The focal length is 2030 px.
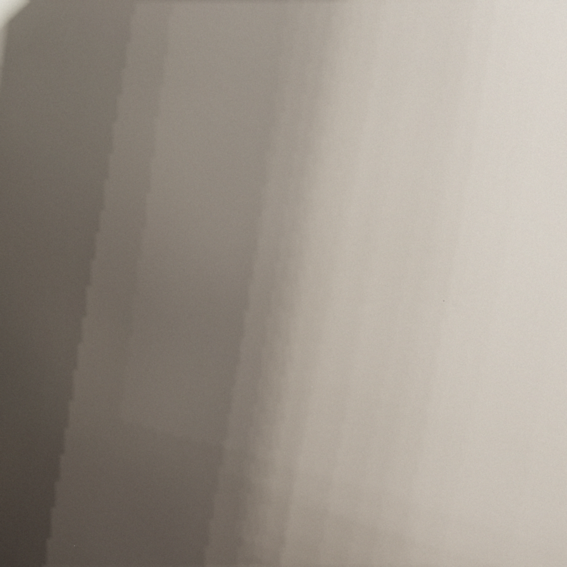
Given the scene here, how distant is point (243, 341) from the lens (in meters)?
3.938

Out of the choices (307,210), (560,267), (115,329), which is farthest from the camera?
(115,329)

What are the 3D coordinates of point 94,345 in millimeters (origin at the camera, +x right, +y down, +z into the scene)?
(-386, 127, 4143)

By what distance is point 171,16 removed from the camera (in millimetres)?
3985

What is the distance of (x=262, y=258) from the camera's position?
3.901m

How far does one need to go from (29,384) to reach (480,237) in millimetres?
1111

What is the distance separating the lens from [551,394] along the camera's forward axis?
11.745ft

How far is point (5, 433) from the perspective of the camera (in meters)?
4.290

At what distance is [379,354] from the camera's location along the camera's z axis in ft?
12.371

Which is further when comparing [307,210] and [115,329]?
[115,329]

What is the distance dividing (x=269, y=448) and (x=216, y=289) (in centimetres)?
32.8

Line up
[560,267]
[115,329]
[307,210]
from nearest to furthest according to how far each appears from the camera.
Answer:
[560,267] → [307,210] → [115,329]

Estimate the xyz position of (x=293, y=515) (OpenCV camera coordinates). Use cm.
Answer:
(2.0, 44.5, 389.9)

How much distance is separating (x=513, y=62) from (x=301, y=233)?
1.788ft

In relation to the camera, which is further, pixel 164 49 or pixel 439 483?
pixel 164 49

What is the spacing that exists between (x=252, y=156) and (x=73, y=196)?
45.1 centimetres

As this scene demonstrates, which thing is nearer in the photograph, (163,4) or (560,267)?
(560,267)

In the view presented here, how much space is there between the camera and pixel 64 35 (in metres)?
4.137

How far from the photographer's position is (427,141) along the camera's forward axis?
368.5 cm

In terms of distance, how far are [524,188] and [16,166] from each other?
3.862ft

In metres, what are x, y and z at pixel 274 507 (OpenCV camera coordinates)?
(-0.017, 0.433, 3.922)

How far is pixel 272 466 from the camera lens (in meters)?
3.918

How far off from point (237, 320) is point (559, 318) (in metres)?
0.689
